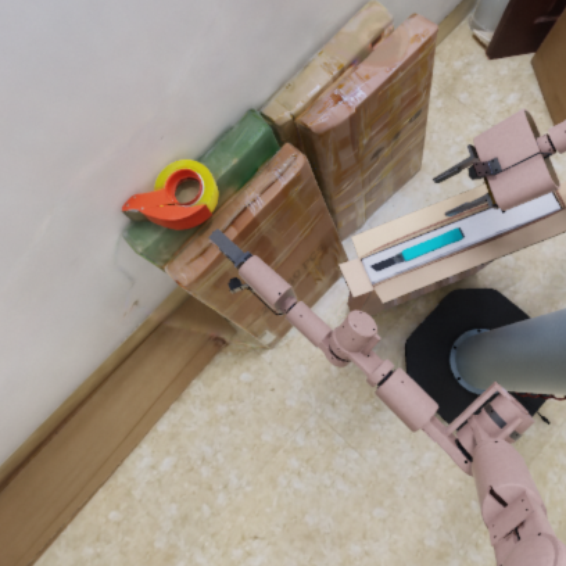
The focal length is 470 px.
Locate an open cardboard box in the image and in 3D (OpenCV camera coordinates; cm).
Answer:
(368, 240), at (18.3, -9.1, 98.6)

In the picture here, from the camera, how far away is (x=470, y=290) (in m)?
1.550

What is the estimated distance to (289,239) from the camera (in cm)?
122.7

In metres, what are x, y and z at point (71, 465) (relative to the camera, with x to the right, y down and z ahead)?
(-0.692, 0.596, 1.580)

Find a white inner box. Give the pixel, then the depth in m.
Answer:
[493,221], 0.977 m

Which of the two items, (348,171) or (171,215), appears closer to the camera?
(171,215)

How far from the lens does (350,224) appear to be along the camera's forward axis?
5.179ft

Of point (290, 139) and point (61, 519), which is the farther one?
point (61, 519)

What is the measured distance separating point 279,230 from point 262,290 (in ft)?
1.130

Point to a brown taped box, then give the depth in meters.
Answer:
[361,117], 1.117 meters

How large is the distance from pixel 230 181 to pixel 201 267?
0.211 meters

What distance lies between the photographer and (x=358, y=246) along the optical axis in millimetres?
986

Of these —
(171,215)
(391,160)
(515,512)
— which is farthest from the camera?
(391,160)

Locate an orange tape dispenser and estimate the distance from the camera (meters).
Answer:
(156, 201), 0.976 meters

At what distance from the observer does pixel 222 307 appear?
1205mm

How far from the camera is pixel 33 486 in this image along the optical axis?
1574 mm

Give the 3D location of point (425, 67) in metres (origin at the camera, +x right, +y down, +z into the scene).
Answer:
(0.368, -0.560, 1.172)

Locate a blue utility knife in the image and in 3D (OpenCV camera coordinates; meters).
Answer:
(416, 251), at (0.282, -0.066, 0.968)

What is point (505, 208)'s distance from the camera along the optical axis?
2.616 ft

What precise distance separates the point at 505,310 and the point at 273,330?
0.776m

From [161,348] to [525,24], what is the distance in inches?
67.18

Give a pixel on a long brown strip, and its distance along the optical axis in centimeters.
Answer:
(119, 408), 160.1 centimeters

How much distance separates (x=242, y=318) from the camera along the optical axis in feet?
4.311
